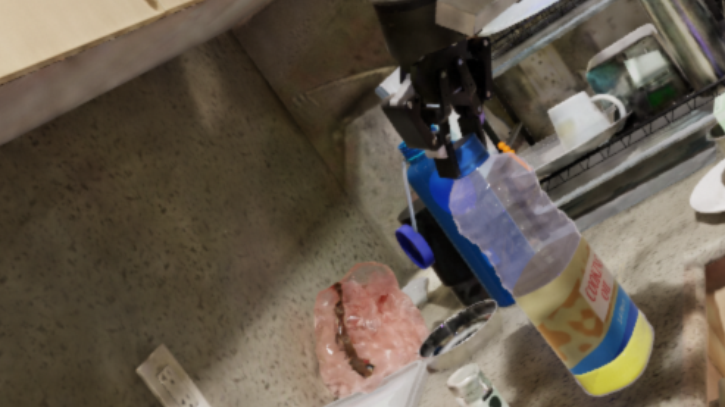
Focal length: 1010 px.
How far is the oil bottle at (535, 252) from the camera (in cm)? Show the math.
Real size ≈ 24.9 cm
Endpoints: (473, 170), (633, 381)
Size in the image = √((633 - 473)² + (381 - 170)²) = 265 px
Depth = focal length · real size / size in the image = 1010 · 24.9 / 265 = 94.9 cm
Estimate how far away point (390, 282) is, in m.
1.508
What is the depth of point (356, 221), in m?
1.945
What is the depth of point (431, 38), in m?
0.850
